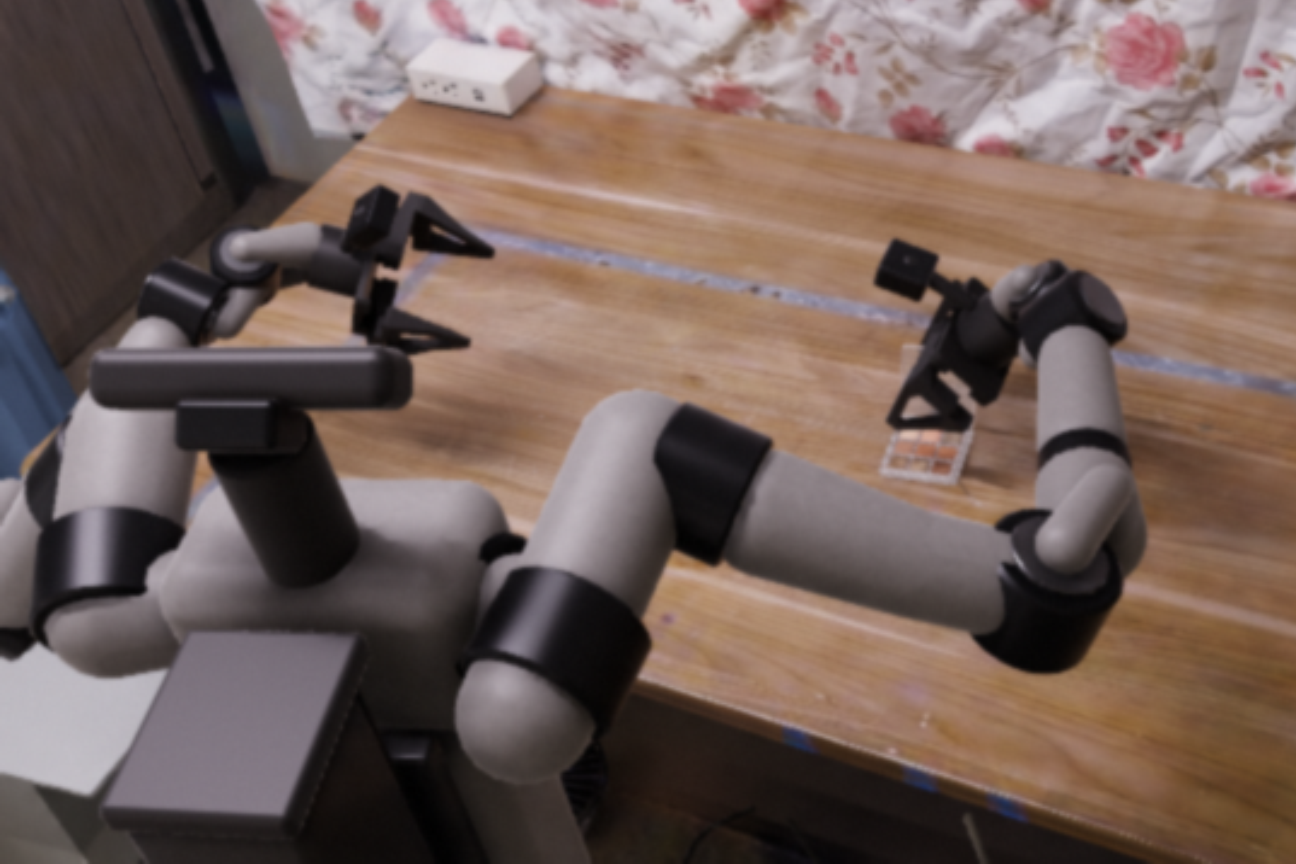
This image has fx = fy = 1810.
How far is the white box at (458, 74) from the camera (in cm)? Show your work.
Physical span ≈ 15.8 cm
Endpoints: (405, 66), (540, 88)
Span in pixels = √((540 − 405)² + (88 − 66)²) = 137 px
Distance = focal length × physical span / span in pixels = 1810 × 15.8 / 137 = 208.7 cm
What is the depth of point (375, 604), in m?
1.034
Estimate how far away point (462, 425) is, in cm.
169.1
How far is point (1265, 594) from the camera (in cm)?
140.5
